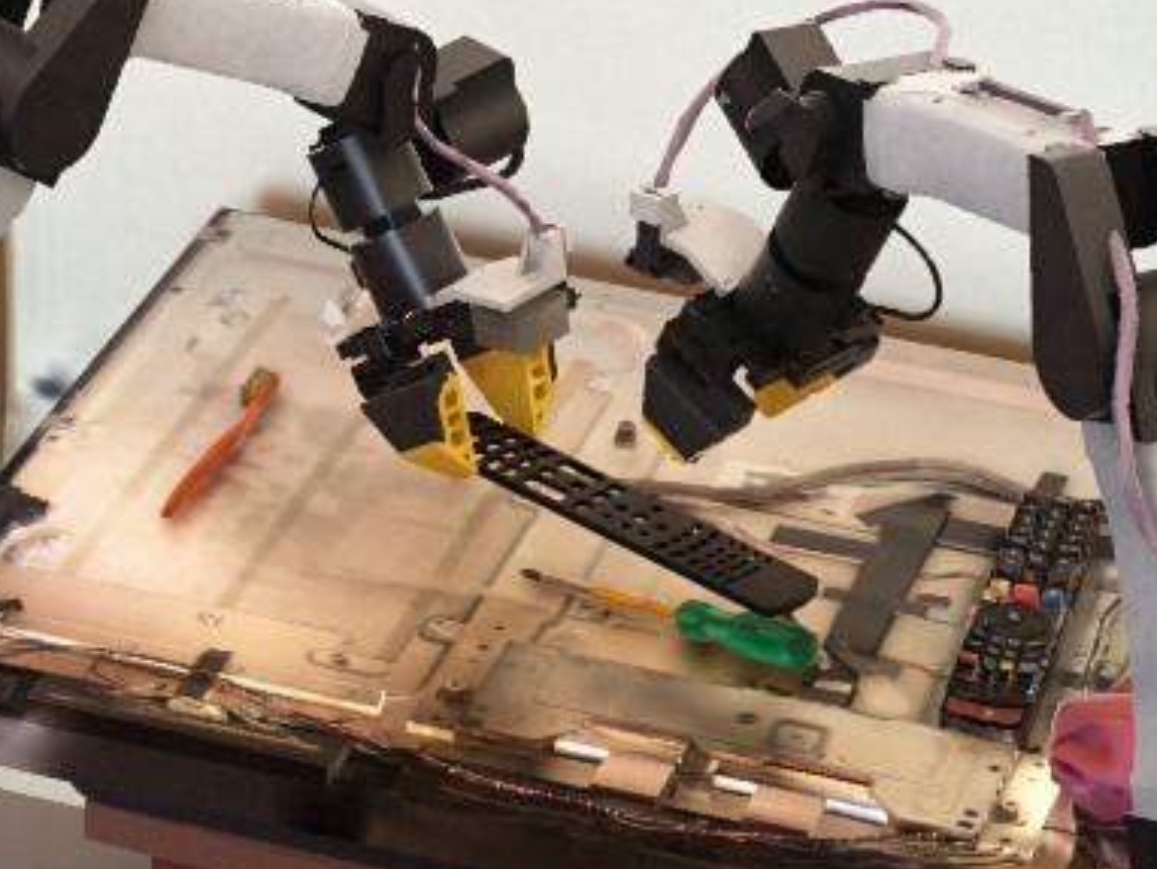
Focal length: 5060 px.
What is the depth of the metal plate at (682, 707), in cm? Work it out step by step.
Actual size ≈ 29.1 cm
Edge pixels: (481, 684), (998, 793)
Size in pixels = sqrt((998 - 481)^2 + (793 - 684)^2) = 528 px
Distance = focal length * actual size / size in pixels = 5060 * 29.1 / 528 = 278.9 cm
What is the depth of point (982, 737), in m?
2.756
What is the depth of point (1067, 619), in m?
2.858
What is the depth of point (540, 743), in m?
2.736
